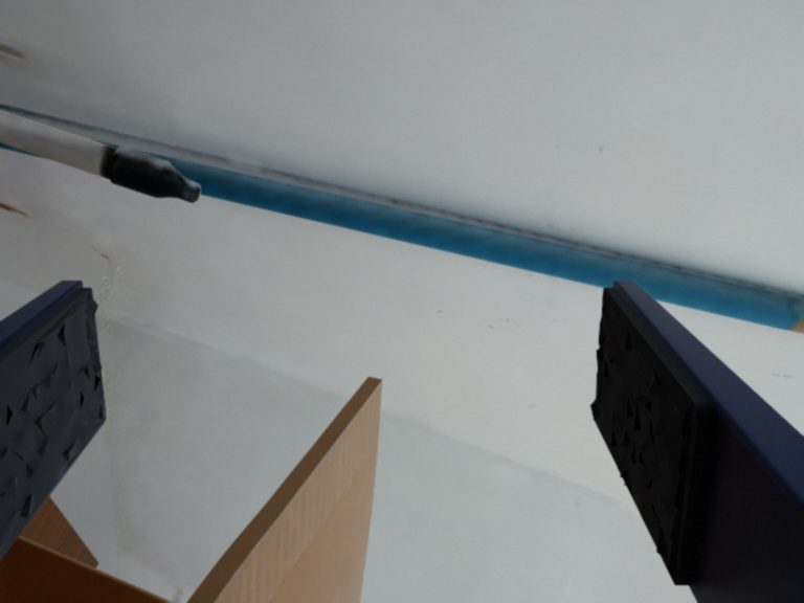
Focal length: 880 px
Prompt: Which way to the brown cardboard carton @ <313, 508> from the tool tip, left or right?
Response: left

Prompt: What depth would a depth sensor at the camera report for the brown cardboard carton @ <313, 508>?
Response: 27.4 centimetres

Prompt: To aim at the brown cardboard carton @ <313, 508>, must I shift up or down in what my camera sees?
Response: down

Prompt: What translation, sideways and vertical only, points the jaws at the point at <338, 431>?
Response: 1.2 centimetres to the left / 7.4 centimetres down

Prompt: For the hand to aim right at the point at <51, 598>, up or down according to its camera?
Response: down

Prompt: In the end effector frame, what up/down move lines me up with the point at <359, 458>?
Response: 9.5 centimetres down

